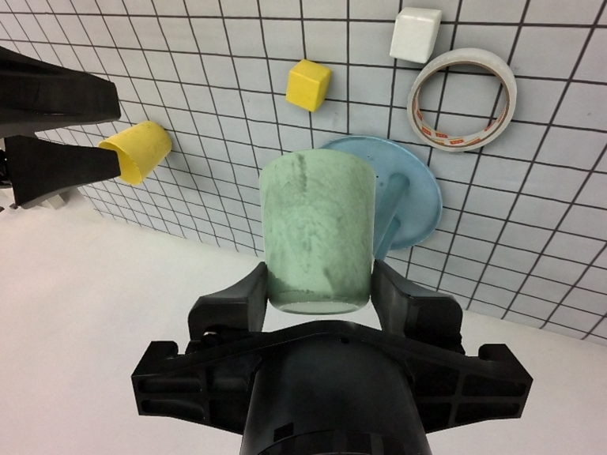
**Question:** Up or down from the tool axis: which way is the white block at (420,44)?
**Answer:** For pointing at the white block at (420,44), the required vertical shift in the gripper's frame is up.

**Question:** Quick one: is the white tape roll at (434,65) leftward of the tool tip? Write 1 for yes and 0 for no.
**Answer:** 0

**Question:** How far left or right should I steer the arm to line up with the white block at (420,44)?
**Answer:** Laterally, the white block at (420,44) lies away from the gripper tips by 8.6 centimetres to the right.

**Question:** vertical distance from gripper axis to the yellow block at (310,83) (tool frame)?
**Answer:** Looking through the wrist camera, the vertical separation between the gripper's forward line and the yellow block at (310,83) is 11.3 centimetres up.

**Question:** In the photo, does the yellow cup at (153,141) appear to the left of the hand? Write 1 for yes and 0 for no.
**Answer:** 1

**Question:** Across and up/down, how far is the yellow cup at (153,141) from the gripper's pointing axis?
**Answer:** The in-plane displacement from the gripper axis to the yellow cup at (153,141) amounts to 23.2 centimetres to the left and 3.7 centimetres up.

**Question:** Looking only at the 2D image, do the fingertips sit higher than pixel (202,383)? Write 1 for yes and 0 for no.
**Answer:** 1.

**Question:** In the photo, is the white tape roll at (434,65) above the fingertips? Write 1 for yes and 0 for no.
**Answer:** 1.

